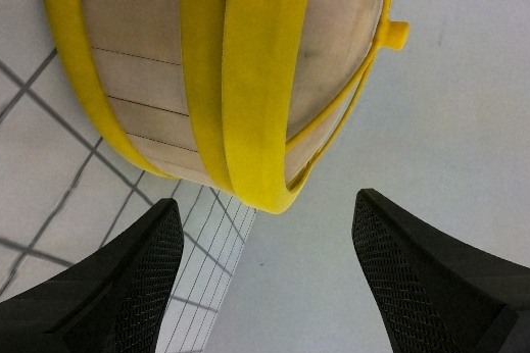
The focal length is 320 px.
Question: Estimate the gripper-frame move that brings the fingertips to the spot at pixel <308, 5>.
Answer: Right: 1.4 centimeters / up: 6.9 centimeters / forward: 1.6 centimeters

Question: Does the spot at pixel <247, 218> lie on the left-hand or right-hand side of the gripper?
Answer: Left

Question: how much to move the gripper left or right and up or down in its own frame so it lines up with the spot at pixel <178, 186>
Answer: Left: 5.6 centimeters / down: 4.2 centimeters

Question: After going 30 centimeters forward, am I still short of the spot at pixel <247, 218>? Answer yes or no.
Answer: No

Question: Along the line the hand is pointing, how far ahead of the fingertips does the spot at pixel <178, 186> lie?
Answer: 9.3 centimeters

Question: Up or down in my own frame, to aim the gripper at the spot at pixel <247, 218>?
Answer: Down

